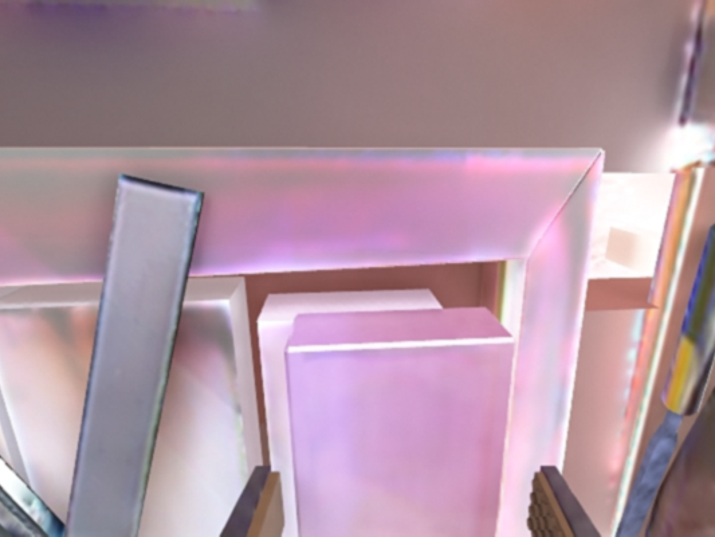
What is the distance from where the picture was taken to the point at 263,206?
4.99 inches

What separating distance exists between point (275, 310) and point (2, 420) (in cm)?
10.0

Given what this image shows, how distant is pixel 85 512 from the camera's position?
14.9 centimetres

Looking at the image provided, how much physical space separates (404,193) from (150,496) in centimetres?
15.0

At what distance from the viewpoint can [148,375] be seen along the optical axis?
0.450ft

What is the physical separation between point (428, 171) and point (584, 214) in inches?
2.24

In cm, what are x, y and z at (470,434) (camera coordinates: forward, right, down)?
(12.4, 3.6, 5.3)

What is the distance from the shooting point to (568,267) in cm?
13.7

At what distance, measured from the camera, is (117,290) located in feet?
0.422

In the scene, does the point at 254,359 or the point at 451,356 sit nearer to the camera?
the point at 451,356

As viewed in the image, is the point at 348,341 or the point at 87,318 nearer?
the point at 348,341

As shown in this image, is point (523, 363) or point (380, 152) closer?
point (380, 152)

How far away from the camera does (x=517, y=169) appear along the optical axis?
0.127 meters

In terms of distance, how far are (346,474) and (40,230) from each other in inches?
4.69

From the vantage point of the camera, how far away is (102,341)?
13.3cm

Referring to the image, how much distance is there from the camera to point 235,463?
0.524 ft

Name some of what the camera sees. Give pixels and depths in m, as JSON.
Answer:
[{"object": "combination square", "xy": [160, 253], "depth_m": 0.127}, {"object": "pale wooden board", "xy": [423, 434], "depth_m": 0.124}]

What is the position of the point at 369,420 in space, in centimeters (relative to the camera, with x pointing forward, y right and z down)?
(12.2, 0.4, 4.7)
